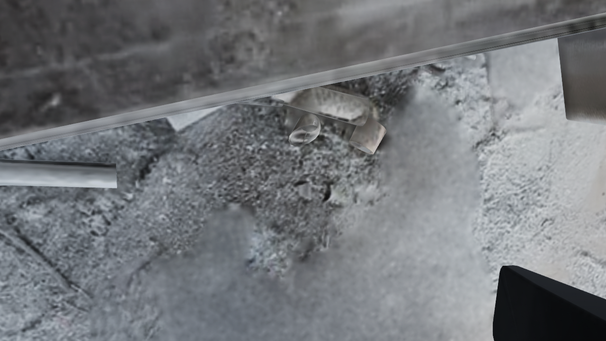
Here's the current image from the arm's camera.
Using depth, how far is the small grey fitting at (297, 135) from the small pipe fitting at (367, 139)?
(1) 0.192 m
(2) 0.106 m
(2) 0.106 m
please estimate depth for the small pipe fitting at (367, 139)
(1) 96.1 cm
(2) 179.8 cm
(1) 96.1 cm
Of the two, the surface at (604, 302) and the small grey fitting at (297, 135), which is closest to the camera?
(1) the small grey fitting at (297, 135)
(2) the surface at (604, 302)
(2) the surface at (604, 302)
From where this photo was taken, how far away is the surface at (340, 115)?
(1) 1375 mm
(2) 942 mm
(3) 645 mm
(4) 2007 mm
(2) 942 mm
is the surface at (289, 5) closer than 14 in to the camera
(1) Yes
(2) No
(1) Yes
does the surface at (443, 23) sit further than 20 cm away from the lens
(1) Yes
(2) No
(1) Yes
